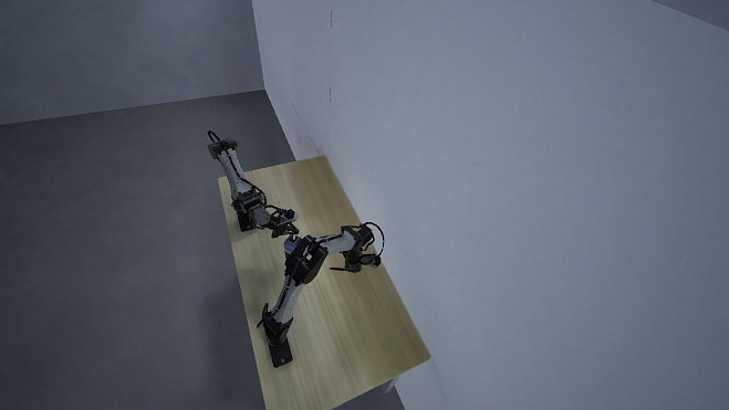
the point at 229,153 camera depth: 1.26 metres
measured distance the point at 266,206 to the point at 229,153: 0.26 metres
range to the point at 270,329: 1.17 metres
